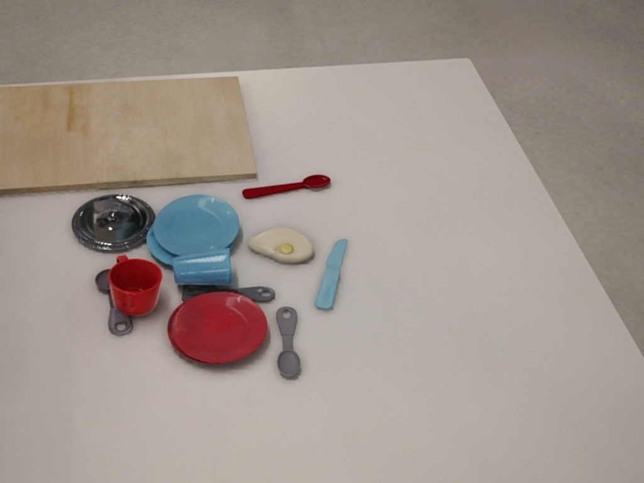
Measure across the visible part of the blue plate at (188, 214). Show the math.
True span ~ 9.9 cm
Edges: (153, 231), (238, 216)
Span in the image = sqrt((238 - 153)**2 + (231 - 216)**2) = 86 px
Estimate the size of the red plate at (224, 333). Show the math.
True span ~ 9.9 cm
Edges: (172, 327), (267, 327)
Span in the image = 267 - 172 = 95 px
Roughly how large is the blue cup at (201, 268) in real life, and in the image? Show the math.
True span ~ 6.2 cm
Edges: (173, 270), (230, 266)
Span in the image = sqrt((230 - 173)**2 + (270 - 266)**2) = 57 px
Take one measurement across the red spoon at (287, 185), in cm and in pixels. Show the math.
True span ~ 11.4 cm
Edges: (242, 193), (330, 179)
Span in the image = sqrt((330 - 242)**2 + (193 - 179)**2) = 89 px
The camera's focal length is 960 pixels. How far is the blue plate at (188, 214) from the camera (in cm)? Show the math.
Distance from the camera = focal length * true span / span in the image = 960 * 9.9 / 86 = 110.5 cm
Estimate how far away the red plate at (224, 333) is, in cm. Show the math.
Distance from the camera = focal length * true span / span in the image = 960 * 9.9 / 95 = 100.0 cm
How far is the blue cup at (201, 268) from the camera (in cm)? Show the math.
Distance from the camera = focal length * true span / span in the image = 960 * 6.2 / 57 = 104.4 cm
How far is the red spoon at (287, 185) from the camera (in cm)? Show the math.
Distance from the camera = focal length * true span / span in the image = 960 * 11.4 / 89 = 123.0 cm
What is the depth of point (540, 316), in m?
1.068
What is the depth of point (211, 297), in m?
1.037
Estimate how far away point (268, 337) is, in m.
1.017
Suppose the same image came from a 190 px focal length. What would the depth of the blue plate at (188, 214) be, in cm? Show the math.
Distance from the camera = focal length * true span / span in the image = 190 * 9.9 / 86 = 21.9 cm
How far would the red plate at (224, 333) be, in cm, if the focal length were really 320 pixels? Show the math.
Distance from the camera = focal length * true span / span in the image = 320 * 9.9 / 95 = 33.3 cm
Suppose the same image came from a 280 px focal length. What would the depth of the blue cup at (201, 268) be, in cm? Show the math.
Distance from the camera = focal length * true span / span in the image = 280 * 6.2 / 57 = 30.5 cm
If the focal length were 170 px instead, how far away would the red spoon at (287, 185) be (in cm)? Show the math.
Distance from the camera = focal length * true span / span in the image = 170 * 11.4 / 89 = 21.8 cm
